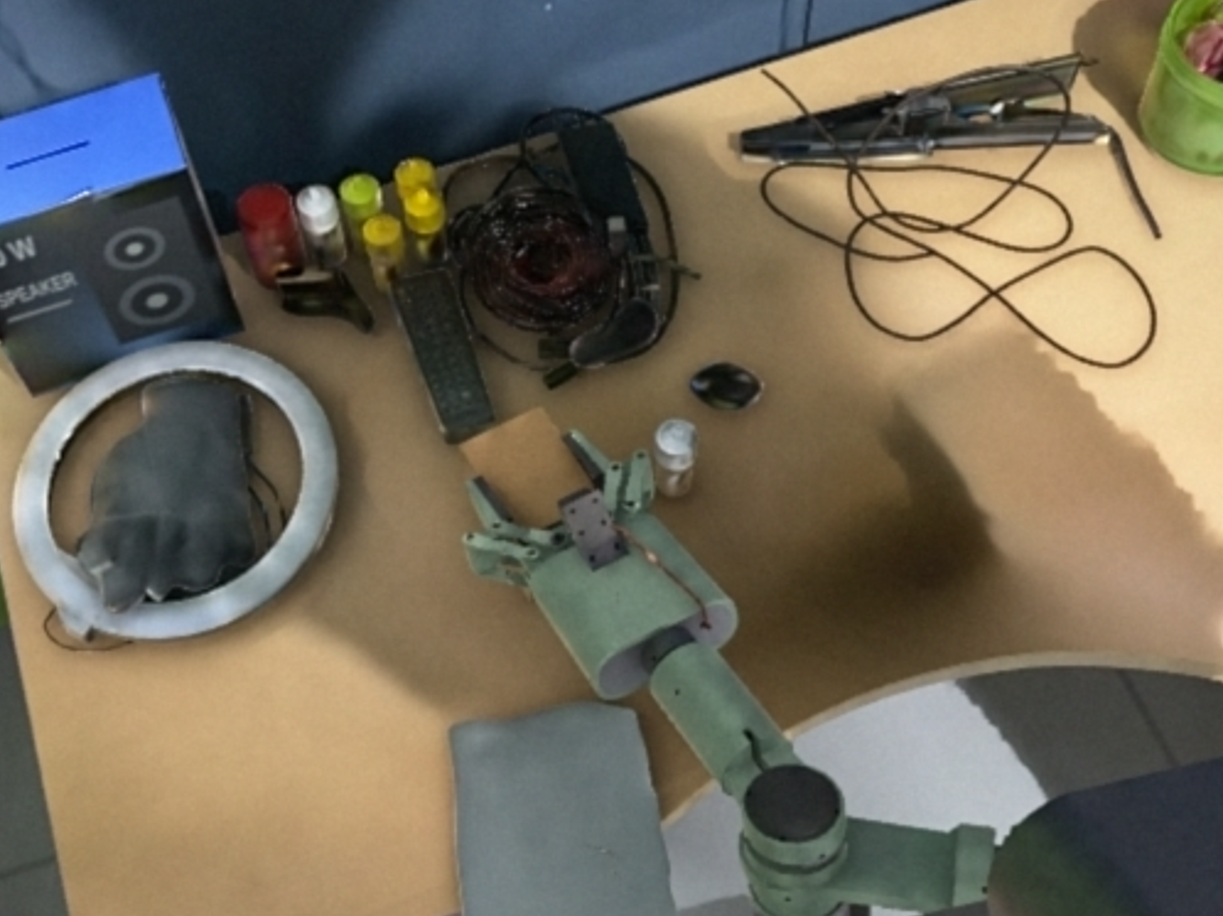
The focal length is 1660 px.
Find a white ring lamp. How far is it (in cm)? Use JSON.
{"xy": [79, 401], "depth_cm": 130.9}
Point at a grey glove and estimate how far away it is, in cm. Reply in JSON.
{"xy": [190, 460], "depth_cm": 126.7}
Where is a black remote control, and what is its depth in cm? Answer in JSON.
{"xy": [430, 315], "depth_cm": 131.8}
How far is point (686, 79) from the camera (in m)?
1.534
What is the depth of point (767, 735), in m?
0.929
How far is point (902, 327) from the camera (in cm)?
128.6
